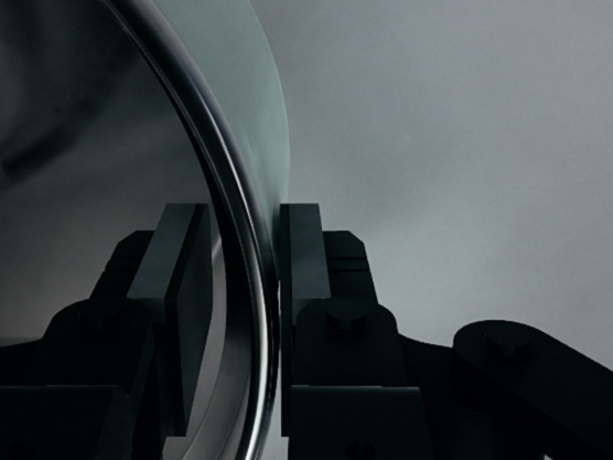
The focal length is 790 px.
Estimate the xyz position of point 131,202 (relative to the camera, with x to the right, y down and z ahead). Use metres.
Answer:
(-0.046, -0.007, 0.204)

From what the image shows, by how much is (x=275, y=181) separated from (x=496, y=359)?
0.204ft

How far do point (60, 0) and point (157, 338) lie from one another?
0.115 m

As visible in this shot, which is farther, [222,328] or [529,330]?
[222,328]

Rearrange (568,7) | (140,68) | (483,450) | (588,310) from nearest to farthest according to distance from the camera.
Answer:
(483,450)
(140,68)
(568,7)
(588,310)

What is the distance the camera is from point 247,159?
0.114 meters

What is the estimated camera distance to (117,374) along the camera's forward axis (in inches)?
3.29

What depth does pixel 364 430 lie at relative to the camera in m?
0.067

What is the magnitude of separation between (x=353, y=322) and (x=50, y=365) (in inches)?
1.35

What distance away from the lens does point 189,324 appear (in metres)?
0.113

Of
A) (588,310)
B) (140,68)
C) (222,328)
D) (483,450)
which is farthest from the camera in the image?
(588,310)

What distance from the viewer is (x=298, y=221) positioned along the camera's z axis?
125 millimetres

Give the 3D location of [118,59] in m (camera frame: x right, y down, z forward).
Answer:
(-0.045, -0.041, 0.189)

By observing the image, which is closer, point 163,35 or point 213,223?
point 163,35

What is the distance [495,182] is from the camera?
0.274 meters

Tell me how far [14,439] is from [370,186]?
0.219 m

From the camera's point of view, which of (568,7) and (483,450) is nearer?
(483,450)

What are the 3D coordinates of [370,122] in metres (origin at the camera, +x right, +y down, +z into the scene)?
(0.022, -0.036, 0.267)

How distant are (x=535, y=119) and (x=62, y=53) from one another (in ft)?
0.509

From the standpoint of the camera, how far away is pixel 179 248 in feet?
0.378

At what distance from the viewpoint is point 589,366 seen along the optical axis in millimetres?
86

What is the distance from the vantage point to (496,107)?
0.864ft

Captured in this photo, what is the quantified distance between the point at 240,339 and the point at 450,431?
0.049m
